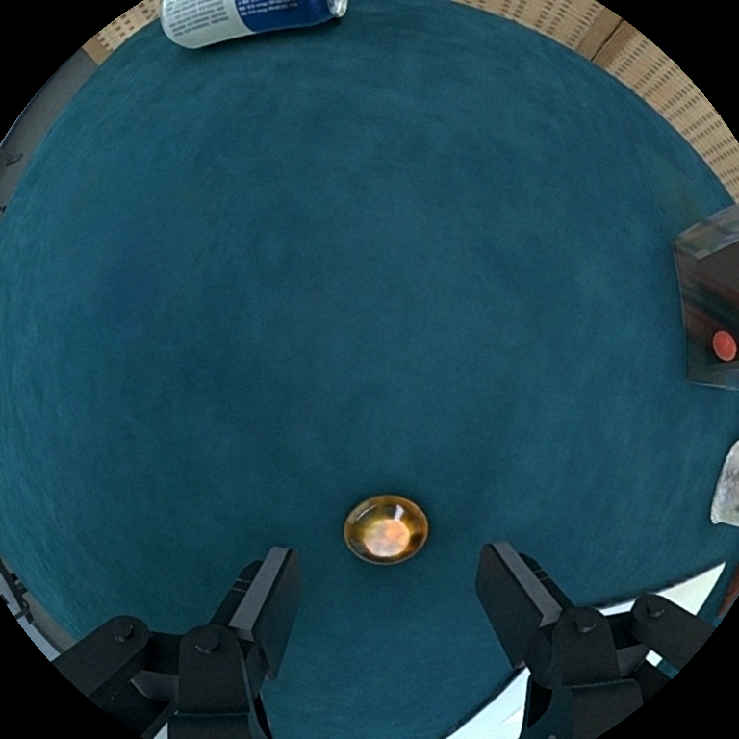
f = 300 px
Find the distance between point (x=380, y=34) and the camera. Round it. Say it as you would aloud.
ten centimetres
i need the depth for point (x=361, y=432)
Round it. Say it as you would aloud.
ten centimetres
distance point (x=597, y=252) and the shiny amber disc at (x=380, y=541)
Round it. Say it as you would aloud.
fifteen centimetres
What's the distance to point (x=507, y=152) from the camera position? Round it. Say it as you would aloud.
ten centimetres
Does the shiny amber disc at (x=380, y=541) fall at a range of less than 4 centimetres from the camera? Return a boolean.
false
